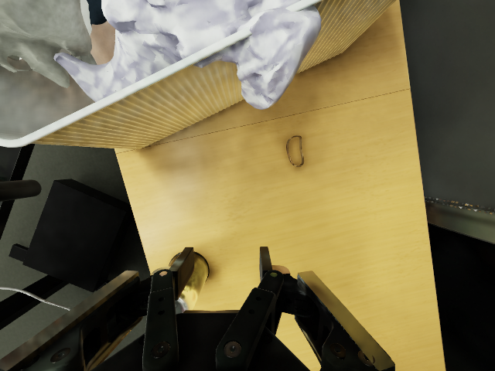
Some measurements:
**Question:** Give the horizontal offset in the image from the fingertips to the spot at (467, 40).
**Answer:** It comes to 296 millimetres to the right.

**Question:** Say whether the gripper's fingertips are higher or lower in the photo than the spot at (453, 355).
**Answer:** The gripper's fingertips are higher in the photo.

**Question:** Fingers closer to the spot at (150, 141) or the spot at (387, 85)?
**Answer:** Pretty sure it's the spot at (150, 141).

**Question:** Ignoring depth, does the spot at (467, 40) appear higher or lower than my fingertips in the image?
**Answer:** In the image, the spot at (467, 40) appears higher than the fingertips.

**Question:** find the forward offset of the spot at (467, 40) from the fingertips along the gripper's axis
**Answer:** Still 106 millimetres.

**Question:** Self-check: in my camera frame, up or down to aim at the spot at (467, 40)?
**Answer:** Head up to aim at the spot at (467, 40).

